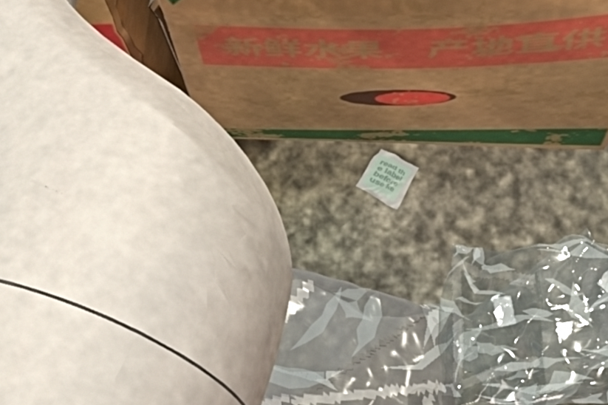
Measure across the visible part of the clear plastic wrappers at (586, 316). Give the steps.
Actual span ≈ 14.0 cm
Endpoints: (577, 235), (596, 403)
Span in pixels = √((596 - 577)² + (403 - 235)²) = 169 px
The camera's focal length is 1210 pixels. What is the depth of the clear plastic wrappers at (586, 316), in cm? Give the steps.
Distance = focal length × actual span / span in pixels = 1210 × 14.0 / 169 = 100.2 cm
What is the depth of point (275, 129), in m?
0.837
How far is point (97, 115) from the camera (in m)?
0.344
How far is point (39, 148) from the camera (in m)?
0.339
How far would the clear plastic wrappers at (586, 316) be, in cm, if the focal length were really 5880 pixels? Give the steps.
Distance = focal length × actual span / span in pixels = 5880 × 14.0 / 169 = 487.1 cm
